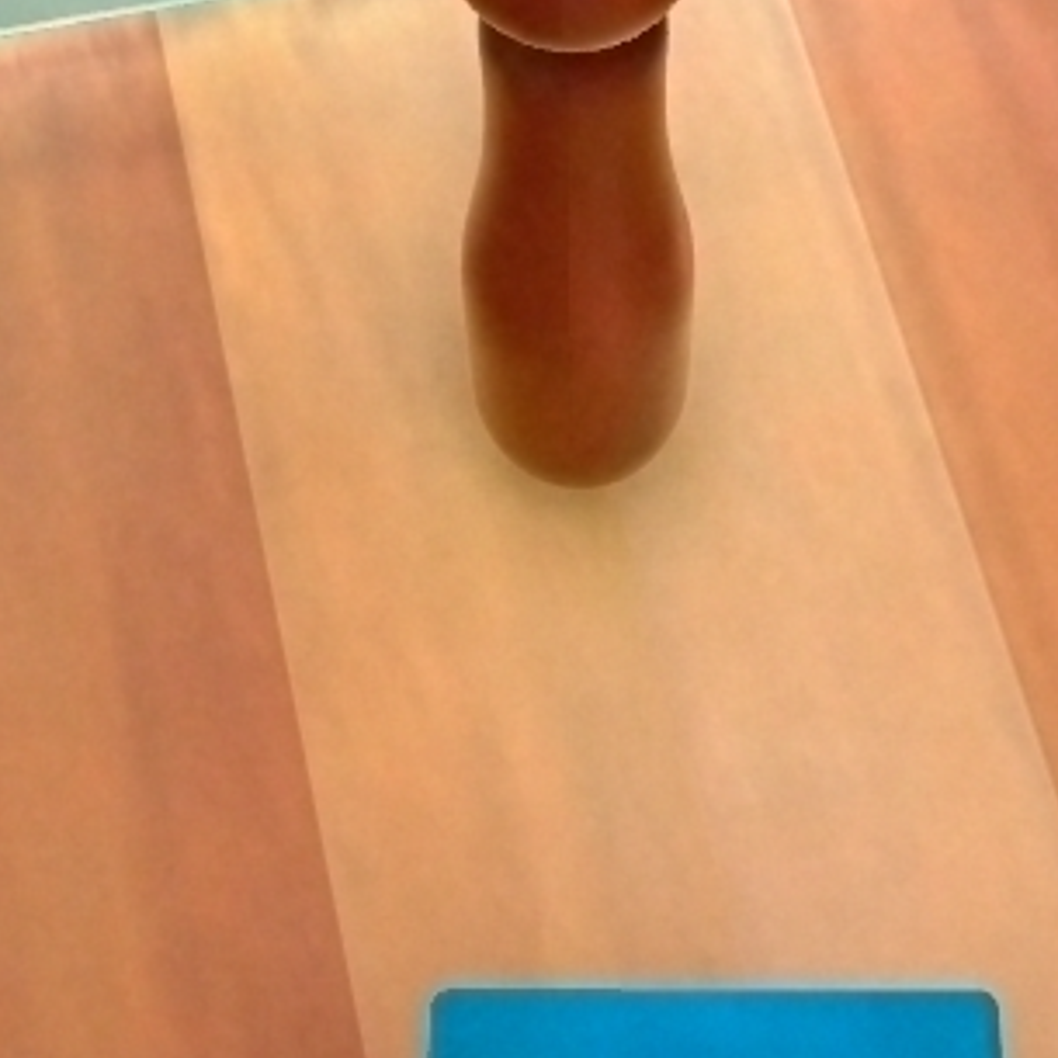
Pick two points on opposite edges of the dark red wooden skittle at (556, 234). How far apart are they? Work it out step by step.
Real span ≈ 1.8 cm
Endpoints: (462, 236), (693, 233)
Span in pixels = sqrt((693 - 462)^2 + (236 - 233)^2) = 231 px
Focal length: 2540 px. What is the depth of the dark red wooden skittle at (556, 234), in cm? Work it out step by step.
Depth = focal length * real span / span in pixels = 2540 * 1.8 / 231 = 19.8 cm
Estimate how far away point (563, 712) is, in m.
0.213
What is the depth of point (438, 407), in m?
0.225
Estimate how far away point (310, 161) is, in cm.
23.7
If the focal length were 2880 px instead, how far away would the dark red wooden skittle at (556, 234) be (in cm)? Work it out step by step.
Depth = focal length * real span / span in pixels = 2880 * 1.8 / 231 = 22.4 cm
